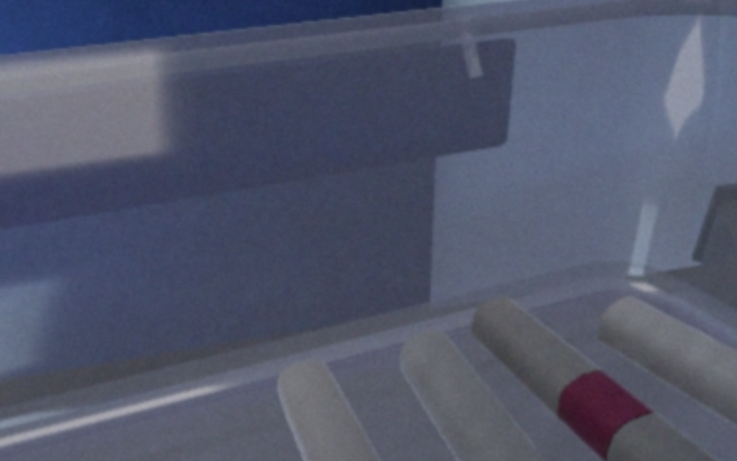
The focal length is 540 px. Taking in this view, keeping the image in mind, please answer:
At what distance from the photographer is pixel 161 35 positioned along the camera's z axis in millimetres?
179

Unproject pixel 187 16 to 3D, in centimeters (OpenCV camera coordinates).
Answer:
(-6.4, -7.5, 17.9)

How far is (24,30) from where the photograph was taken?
0.163 metres

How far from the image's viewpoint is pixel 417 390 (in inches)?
4.90

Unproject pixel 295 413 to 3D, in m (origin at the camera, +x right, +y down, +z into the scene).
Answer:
(-0.016, 0.037, 0.111)

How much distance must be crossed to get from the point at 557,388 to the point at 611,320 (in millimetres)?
29

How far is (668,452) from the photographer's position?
0.105m

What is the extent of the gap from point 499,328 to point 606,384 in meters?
0.025

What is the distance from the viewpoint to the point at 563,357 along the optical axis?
0.126 metres

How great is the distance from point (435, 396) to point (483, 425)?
0.012m

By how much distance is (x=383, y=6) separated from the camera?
202 millimetres

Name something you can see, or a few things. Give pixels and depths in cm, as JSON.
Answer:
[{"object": "white marker", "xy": [571, 380], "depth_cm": 12.1}]

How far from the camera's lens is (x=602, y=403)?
4.53 inches

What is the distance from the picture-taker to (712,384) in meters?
0.125
